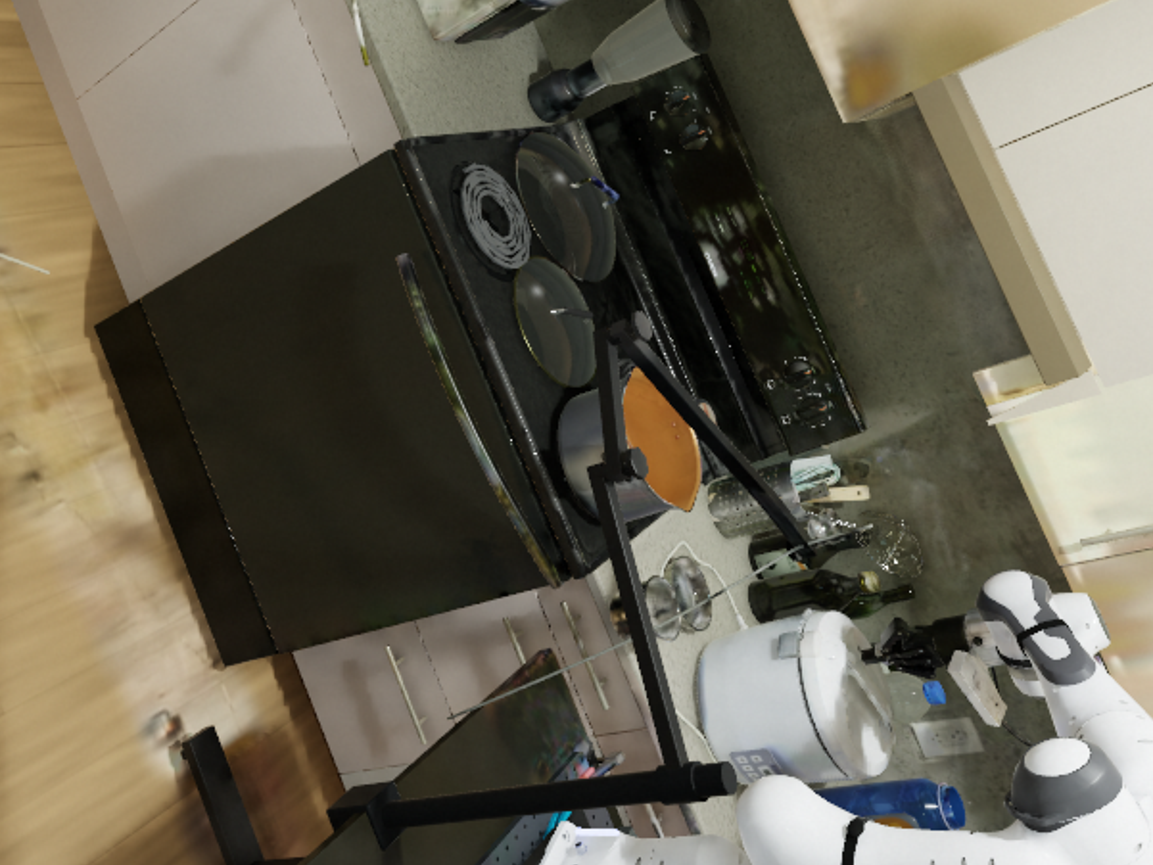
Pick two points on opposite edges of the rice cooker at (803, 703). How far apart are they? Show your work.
Physical size ≈ 33.5 cm
Endpoints: (706, 734), (886, 678)
Size in the image = √((886 - 706)² + (734 - 678)²) = 189 px
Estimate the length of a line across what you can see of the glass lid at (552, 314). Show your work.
Physical size ≈ 24.3 cm
Endpoints: (526, 262), (587, 385)
Size in the image = √((587 - 526)² + (385 - 262)²) = 137 px
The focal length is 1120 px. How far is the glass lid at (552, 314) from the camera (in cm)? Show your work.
Depth = focal length · physical size / size in the image = 1120 · 24.3 / 137 = 198.7 cm
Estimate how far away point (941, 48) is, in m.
1.701
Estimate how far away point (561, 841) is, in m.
1.545
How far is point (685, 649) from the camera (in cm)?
197.4
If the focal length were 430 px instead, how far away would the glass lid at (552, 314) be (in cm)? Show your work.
Depth = focal length · physical size / size in the image = 430 · 24.3 / 137 = 76.3 cm
